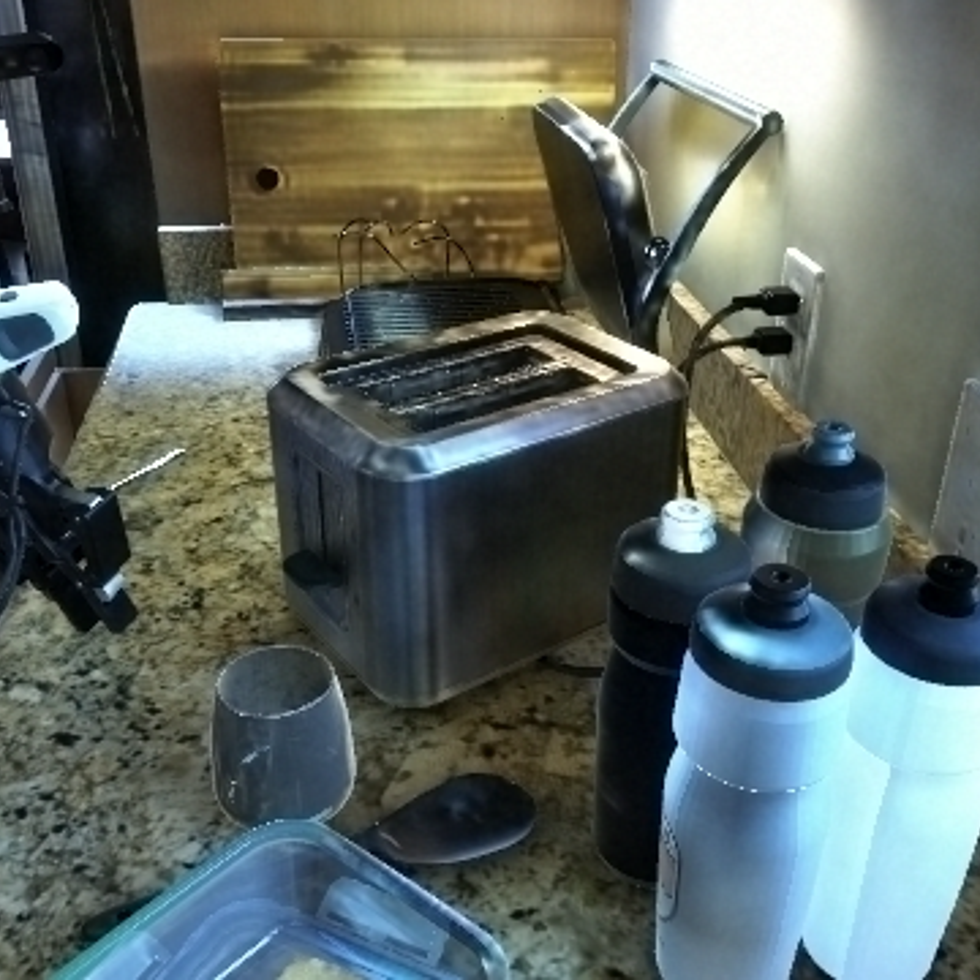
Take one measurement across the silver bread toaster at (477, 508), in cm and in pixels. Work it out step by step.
Real span ~ 28.7 cm
Edge pixels: (280, 554), (680, 461)
Span in pixels = sqrt((680 - 280)**2 + (554 - 461)**2) = 411 px
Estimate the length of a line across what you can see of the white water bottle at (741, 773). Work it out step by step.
Real span ~ 7.0 cm
Edge pixels: (670, 764), (829, 784)
Span in pixels = sqrt((829 - 670)**2 + (784 - 764)**2) = 160 px
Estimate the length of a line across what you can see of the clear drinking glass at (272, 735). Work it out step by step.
Real span ~ 7.8 cm
Edge pixels: (210, 743), (350, 727)
Span in pixels = sqrt((350 - 210)**2 + (743 - 727)**2) = 141 px
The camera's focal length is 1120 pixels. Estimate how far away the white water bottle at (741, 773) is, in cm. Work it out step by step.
Depth = focal length * real span / span in pixels = 1120 * 7.0 / 160 = 49.0 cm
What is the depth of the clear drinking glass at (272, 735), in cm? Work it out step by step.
Depth = focal length * real span / span in pixels = 1120 * 7.8 / 141 = 62.0 cm
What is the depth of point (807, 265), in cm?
91.7
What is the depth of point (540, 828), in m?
0.659
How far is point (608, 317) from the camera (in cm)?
113.8
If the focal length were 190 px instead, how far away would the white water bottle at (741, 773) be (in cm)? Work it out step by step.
Depth = focal length * real span / span in pixels = 190 * 7.0 / 160 = 8.3 cm
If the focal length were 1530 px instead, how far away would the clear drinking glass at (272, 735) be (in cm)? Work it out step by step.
Depth = focal length * real span / span in pixels = 1530 * 7.8 / 141 = 84.6 cm
